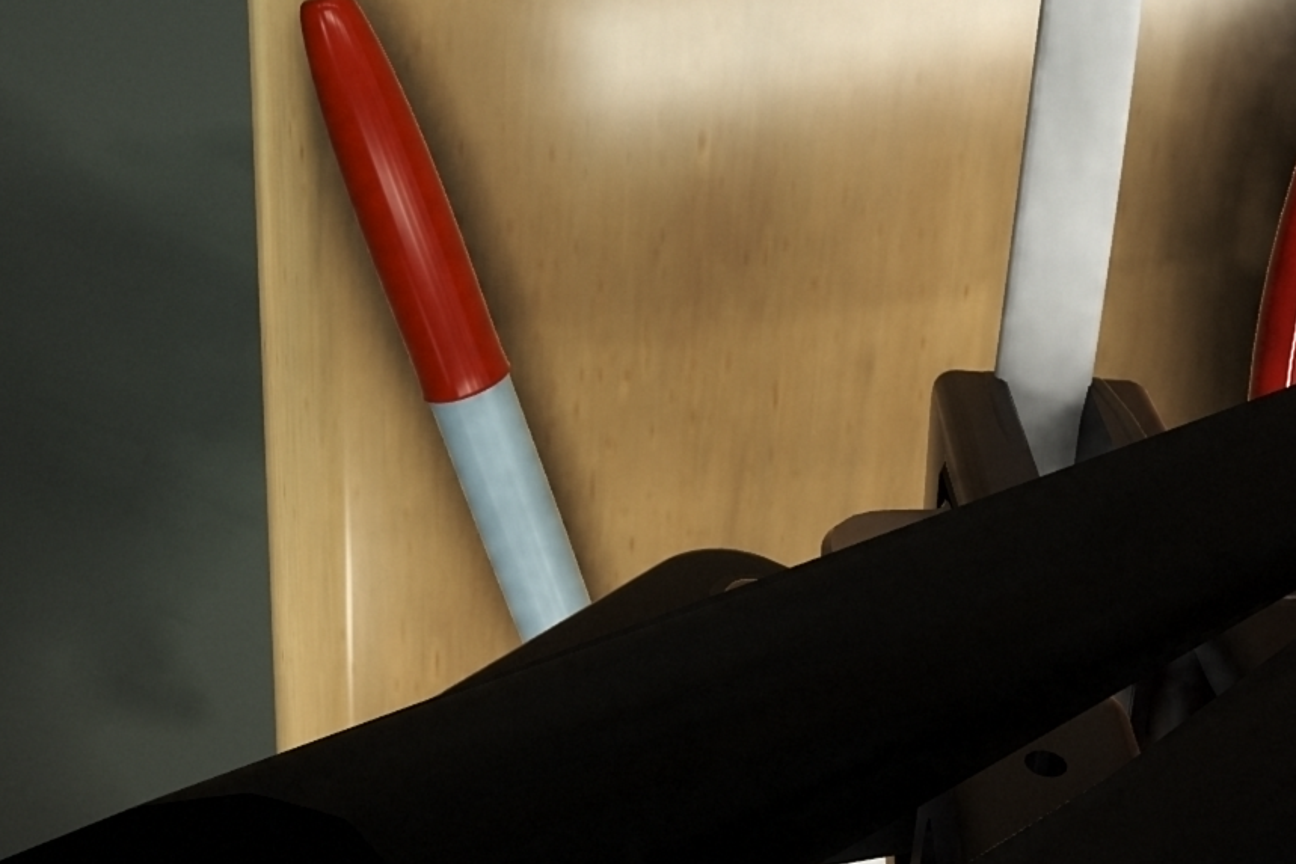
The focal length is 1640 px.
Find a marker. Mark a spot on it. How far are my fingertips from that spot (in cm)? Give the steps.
Where the fingertips would meet: pixel (1027, 462), depth ≈ 16.8 cm
Marker: pixel (510, 526), depth ≈ 22.0 cm
Ahead = object depth - fingertip depth = 22.0 - 16.8 = 5.2 cm
Right of the fingertips ≈ -6.0 cm
Down from the fingertips ≈ 1.4 cm
Total distance = sqrt(ahead^2 + right^2 + down^2) = sqrt(5.2^2 + (-6.0)^2 + 1.4^2) = 8.1 cm
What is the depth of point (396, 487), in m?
0.23
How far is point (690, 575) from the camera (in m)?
0.12
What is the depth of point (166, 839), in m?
0.02
